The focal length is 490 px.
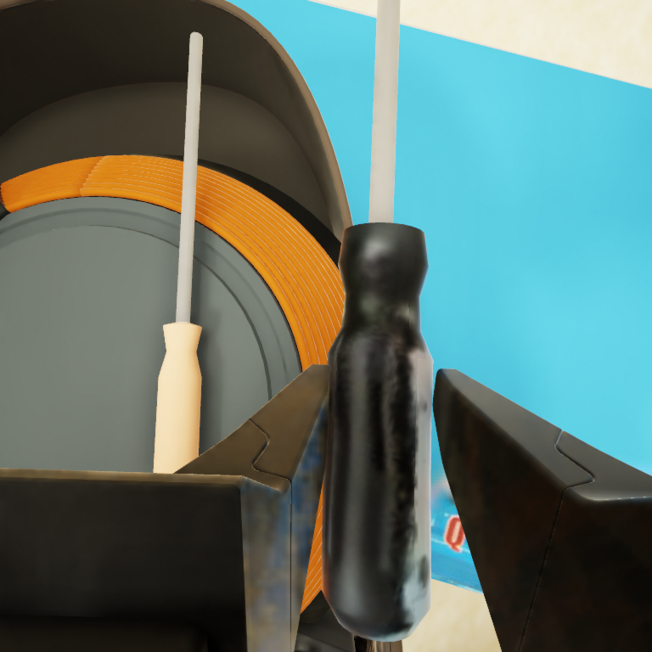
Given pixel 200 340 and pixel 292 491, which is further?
pixel 200 340

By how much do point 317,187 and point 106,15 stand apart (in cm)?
12.3

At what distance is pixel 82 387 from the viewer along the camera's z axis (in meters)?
0.160

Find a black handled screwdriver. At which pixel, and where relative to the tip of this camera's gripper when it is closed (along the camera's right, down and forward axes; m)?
[394, 401], offset (0.004, 0.002, -0.008)

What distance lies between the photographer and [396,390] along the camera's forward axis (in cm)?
10.6

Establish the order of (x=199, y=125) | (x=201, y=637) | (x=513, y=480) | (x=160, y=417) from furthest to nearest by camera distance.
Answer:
(x=199, y=125), (x=160, y=417), (x=513, y=480), (x=201, y=637)

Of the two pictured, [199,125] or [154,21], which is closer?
[154,21]

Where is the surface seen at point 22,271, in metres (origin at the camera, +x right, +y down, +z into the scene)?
(-0.103, -0.019, 0.166)

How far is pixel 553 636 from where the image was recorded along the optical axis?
0.210 ft

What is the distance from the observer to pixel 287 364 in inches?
6.33

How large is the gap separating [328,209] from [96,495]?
223 mm

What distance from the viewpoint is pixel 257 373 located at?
160 millimetres

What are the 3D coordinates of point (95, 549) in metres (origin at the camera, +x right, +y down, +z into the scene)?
(-0.019, 0.018, 0.040)

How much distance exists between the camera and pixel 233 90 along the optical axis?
26.6 centimetres

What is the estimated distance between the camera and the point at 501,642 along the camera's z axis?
0.257 feet

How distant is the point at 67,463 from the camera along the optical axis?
6.13 inches
